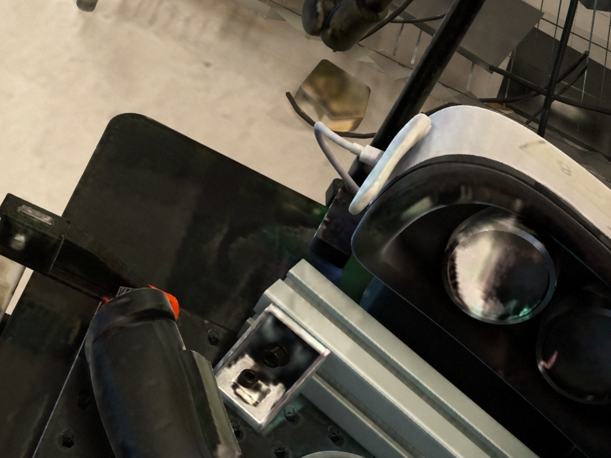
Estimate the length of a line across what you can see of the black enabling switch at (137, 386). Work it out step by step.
Physical span ≈ 5.9 cm
Edge pixels: (96, 401), (210, 362)
Apparent span = sqrt((210 - 96)^2 + (401 - 362)^2) = 120 px
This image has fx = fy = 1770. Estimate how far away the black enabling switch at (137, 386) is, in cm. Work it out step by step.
Distance from the camera = focal length * physical span / apparent span = 1770 * 5.9 / 120 = 87.0 cm
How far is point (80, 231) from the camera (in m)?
0.891
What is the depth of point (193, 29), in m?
2.279
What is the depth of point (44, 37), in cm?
216.1
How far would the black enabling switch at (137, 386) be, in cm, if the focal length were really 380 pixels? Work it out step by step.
Distance from the camera = focal length * physical span / apparent span = 380 * 5.9 / 120 = 18.7 cm
